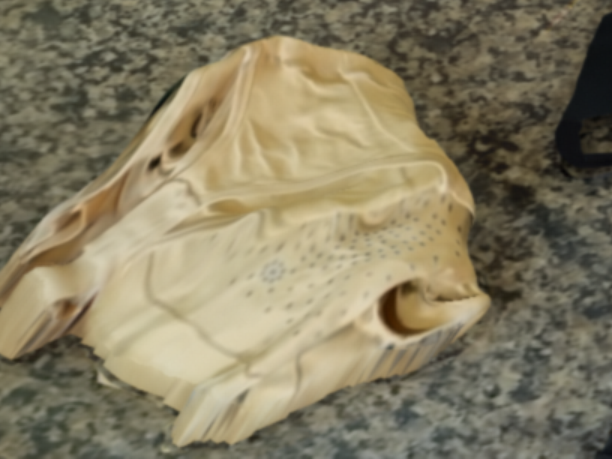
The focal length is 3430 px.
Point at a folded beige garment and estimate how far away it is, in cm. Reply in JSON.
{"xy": [344, 254], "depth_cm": 181.4}
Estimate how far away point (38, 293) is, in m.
1.869
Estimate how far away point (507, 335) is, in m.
1.797
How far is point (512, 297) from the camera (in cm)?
182.2
